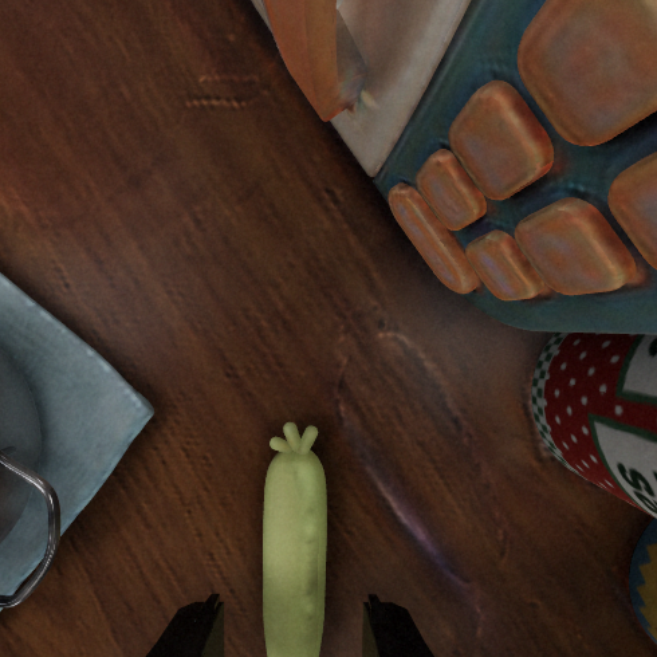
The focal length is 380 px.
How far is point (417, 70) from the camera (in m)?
0.073
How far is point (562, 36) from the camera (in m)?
0.043
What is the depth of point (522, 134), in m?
0.057
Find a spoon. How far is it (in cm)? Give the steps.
Location: (284, 522)
Edges: (262, 594), (324, 594)
Size in the image = 324 - 262 = 62 px
Actual size ≈ 2.0 cm
Depth = focal length * actual size / size in the image = 380 * 2.0 / 62 = 12.3 cm
